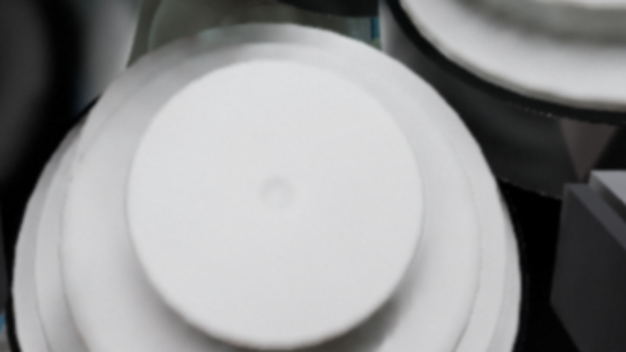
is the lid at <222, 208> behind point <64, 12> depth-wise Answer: no
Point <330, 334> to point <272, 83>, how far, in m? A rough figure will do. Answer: 0.03
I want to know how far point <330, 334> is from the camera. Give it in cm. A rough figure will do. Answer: 9
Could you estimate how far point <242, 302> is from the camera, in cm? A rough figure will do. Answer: 9
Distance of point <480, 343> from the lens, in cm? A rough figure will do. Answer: 10
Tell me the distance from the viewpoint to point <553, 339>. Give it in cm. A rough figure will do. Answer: 14
